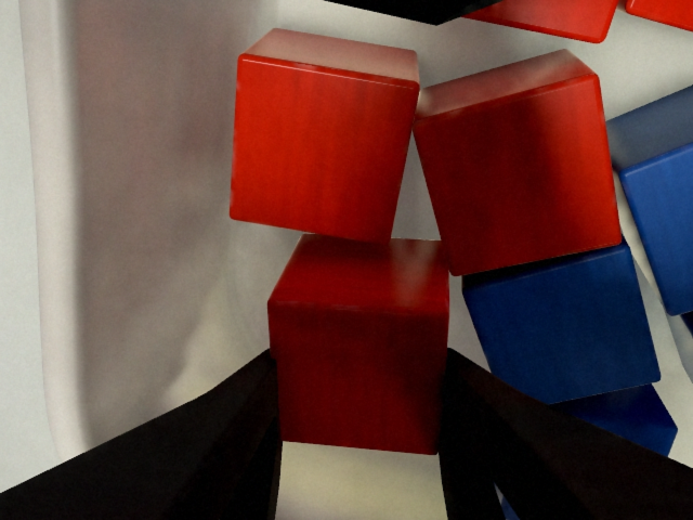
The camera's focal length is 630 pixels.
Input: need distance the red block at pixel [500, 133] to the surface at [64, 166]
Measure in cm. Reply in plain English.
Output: Between the red block at pixel [500, 133] and the surface at [64, 166], the distance is 6.9cm.
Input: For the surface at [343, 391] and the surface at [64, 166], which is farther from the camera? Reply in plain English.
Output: Of the surface at [343, 391] and the surface at [64, 166], the camera is farther from the surface at [343, 391].
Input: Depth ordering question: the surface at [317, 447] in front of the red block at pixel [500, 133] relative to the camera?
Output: no
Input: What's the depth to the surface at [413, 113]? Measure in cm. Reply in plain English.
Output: From the viewpoint of this photo, the surface at [413, 113] is 10.9cm away.
